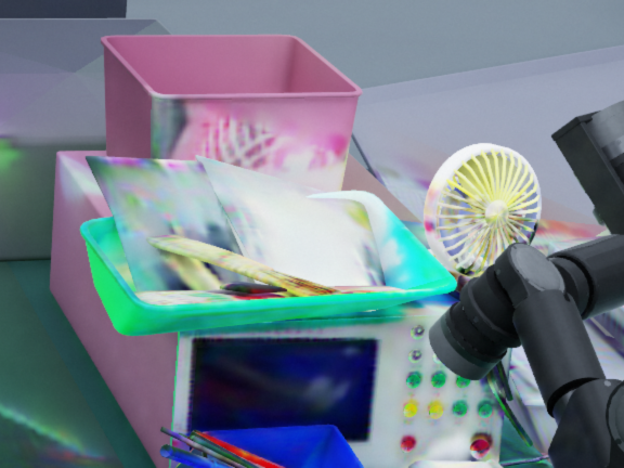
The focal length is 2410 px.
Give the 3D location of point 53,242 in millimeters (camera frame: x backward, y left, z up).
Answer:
(-2434, 260, -8)

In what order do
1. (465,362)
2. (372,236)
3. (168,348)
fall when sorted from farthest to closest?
(372,236), (168,348), (465,362)

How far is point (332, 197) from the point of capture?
2.195 meters

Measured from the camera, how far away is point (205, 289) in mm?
2054

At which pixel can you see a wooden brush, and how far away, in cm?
[217,258], 203.1 cm

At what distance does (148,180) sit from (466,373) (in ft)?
1.359

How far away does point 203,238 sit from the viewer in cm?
209.3

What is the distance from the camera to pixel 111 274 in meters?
1.960

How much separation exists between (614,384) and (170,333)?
1.541 feet

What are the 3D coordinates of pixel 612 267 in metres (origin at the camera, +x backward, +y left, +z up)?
(-1.941, -0.242, -0.027)

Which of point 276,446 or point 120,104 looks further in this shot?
point 120,104

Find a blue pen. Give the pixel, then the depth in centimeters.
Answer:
(177,454), 187.7 centimeters

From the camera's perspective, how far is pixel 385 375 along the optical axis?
207.2 centimetres

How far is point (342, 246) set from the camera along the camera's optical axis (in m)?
2.131

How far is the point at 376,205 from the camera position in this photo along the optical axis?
2.184 metres

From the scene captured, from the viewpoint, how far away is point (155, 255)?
2.063 m

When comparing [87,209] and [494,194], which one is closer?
[494,194]

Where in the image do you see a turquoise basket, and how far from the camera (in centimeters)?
(426, 276), 205.2 centimeters

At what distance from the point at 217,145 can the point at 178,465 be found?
1.177ft

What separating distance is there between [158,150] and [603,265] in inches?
19.32
